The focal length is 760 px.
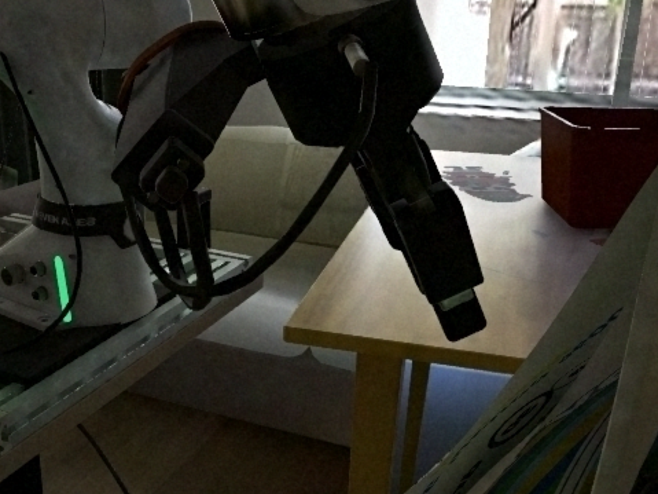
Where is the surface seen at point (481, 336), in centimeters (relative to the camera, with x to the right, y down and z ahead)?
(9.5, 5.6, 48.2)

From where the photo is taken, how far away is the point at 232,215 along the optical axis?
93.37 inches

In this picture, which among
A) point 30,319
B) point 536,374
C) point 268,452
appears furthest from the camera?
point 268,452

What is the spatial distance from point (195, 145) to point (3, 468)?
21.53 inches

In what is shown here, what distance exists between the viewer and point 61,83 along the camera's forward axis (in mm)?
758

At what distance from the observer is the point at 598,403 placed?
1.006 ft

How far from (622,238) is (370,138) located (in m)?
0.140

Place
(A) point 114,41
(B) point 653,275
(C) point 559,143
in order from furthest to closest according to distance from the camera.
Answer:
(A) point 114,41 > (C) point 559,143 > (B) point 653,275

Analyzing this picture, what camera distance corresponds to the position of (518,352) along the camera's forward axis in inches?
18.18

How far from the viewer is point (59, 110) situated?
77.4cm

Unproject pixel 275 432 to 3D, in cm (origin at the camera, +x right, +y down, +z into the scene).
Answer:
(-14.7, 50.7, 207.6)

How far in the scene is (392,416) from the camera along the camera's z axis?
537 mm

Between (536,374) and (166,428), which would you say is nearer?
(536,374)

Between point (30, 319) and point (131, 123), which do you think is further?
point (30, 319)

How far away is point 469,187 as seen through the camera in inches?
33.15

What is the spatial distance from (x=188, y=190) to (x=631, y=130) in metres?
0.509

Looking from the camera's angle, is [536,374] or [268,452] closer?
[536,374]

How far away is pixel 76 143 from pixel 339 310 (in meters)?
0.421

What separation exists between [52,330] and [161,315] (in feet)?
0.430

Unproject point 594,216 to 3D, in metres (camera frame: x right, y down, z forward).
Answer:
(0.239, -0.027, 0.698)

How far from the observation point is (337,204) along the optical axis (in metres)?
2.281

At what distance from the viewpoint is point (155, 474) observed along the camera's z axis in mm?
1880

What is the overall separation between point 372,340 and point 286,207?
73.38 inches
